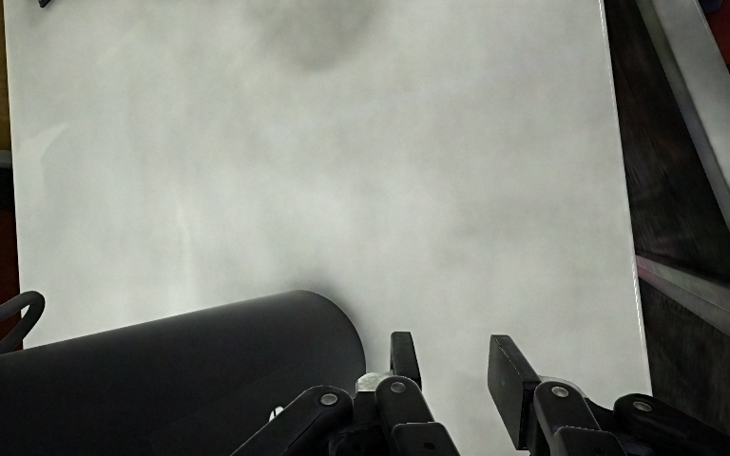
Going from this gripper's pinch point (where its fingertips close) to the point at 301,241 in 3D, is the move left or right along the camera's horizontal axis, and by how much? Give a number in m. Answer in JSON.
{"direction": "left", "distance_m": 0.069}

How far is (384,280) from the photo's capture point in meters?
0.237

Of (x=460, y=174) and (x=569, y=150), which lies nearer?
(x=569, y=150)

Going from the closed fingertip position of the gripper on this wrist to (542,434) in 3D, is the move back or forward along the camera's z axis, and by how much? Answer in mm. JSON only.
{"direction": "back", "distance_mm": 47}

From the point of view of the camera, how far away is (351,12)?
0.808 feet

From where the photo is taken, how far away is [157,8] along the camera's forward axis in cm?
31.1

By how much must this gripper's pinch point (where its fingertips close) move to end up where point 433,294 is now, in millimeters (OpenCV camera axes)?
(4, -14, 61)

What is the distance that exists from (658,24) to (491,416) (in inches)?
9.01

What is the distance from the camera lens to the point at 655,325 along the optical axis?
2.261 ft

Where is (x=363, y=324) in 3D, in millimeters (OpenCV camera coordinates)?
(-1, 53, 242)

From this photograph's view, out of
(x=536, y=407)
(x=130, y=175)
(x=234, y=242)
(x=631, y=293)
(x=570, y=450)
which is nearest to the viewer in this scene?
(x=570, y=450)

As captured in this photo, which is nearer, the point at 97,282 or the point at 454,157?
the point at 454,157

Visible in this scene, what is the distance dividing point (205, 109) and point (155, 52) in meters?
0.066

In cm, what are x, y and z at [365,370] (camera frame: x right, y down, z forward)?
(0.0, 7.6, 23.6)

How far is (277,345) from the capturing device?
18.0cm

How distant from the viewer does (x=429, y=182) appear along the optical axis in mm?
227

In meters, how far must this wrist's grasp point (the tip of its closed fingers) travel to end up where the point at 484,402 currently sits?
0.068

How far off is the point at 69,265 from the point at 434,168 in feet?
1.005

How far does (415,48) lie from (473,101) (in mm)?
43

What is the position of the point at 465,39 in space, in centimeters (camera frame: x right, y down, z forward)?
(5.0, -9.4, 21.9)

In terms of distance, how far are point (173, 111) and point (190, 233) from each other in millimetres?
86

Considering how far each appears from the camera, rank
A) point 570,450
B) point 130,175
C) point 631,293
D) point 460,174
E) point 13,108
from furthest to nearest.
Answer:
point 13,108 > point 130,175 > point 460,174 > point 631,293 > point 570,450

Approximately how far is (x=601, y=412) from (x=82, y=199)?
373mm

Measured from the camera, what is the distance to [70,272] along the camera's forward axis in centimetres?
35.1

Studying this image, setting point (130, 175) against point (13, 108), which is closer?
point (130, 175)

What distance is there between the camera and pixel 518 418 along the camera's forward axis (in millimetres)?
129

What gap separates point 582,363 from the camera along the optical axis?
0.645 feet
